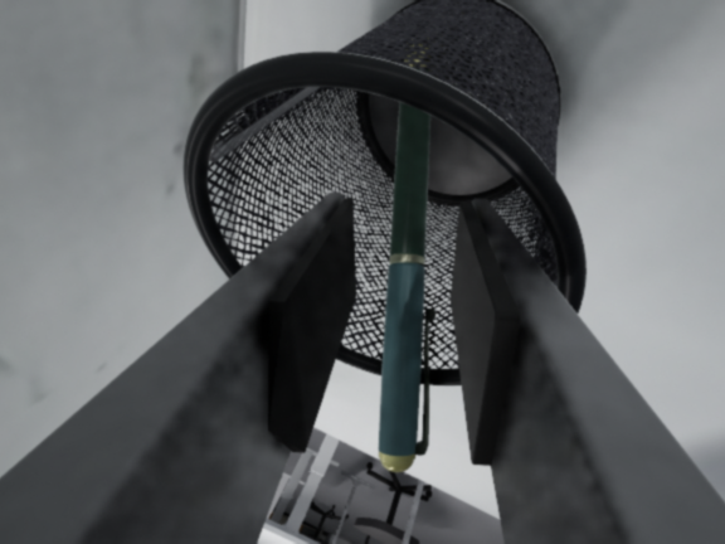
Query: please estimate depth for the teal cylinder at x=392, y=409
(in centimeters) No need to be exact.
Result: 10
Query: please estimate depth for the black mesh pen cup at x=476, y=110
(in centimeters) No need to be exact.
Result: 5
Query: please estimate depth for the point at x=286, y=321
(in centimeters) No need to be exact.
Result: 5
